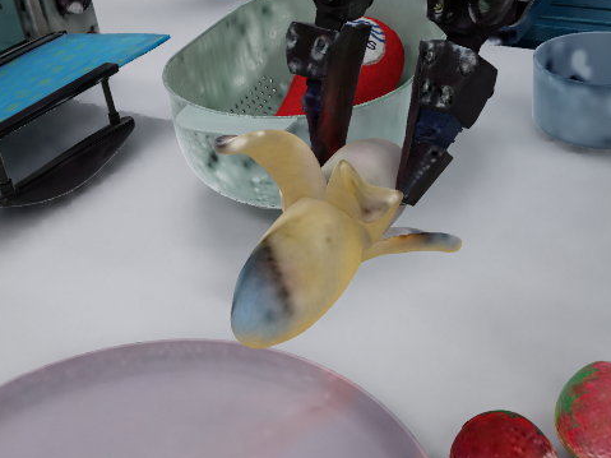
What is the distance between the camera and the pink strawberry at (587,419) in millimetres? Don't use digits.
Four hundred ten millimetres
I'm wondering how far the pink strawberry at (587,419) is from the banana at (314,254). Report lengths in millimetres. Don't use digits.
One hundred fifty millimetres
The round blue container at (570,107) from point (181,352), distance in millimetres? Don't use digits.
Three hundred fifty-three millimetres
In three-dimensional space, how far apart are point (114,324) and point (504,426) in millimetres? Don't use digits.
Two hundred forty-eight millimetres
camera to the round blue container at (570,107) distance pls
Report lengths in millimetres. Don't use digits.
Six hundred seventy-eight millimetres
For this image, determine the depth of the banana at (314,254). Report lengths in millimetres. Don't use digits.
Three hundred fifty-eight millimetres
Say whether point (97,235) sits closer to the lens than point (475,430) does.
No
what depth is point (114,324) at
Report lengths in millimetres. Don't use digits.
Five hundred forty-five millimetres
